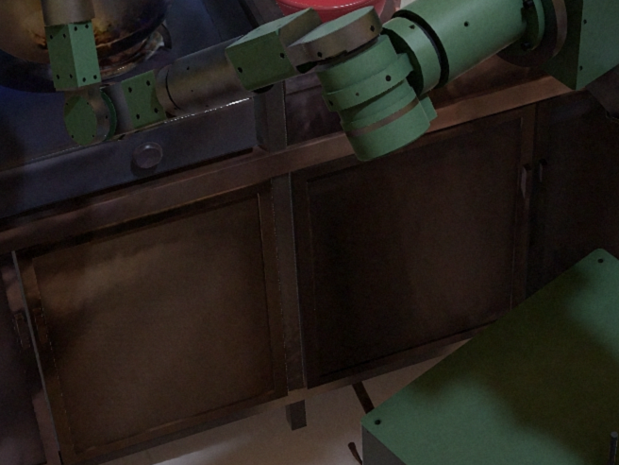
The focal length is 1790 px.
[request] What depth does the camera see point (486, 402) at? Answer in a sentence.
[reply] The distance between the lens and point (486, 402) is 2.62 meters.
[request] Would the cupboard door at (106, 344) be more than 1 meter from the camera in this shot? Yes or no?
[reply] Yes
[request] Say the depth of point (549, 413). Answer in a sentence.
[reply] Point (549, 413) appears at a camera distance of 2.60 meters.
